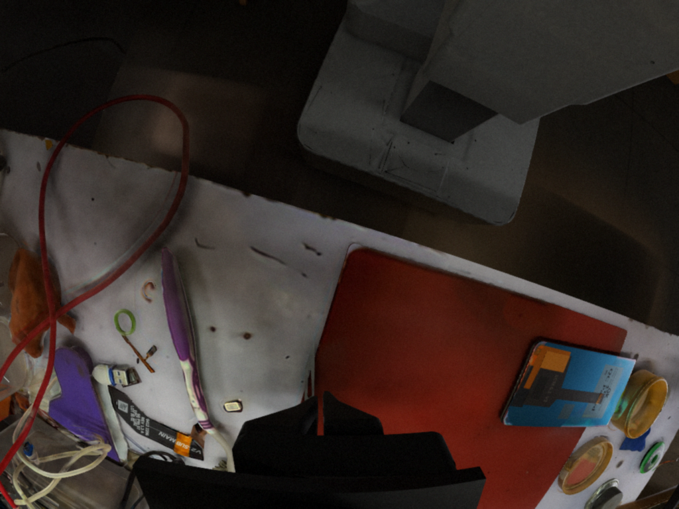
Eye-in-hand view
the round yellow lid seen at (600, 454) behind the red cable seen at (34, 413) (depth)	0.092m
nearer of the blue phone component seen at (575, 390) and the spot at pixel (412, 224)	the blue phone component seen at (575, 390)
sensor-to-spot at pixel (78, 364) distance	0.177m
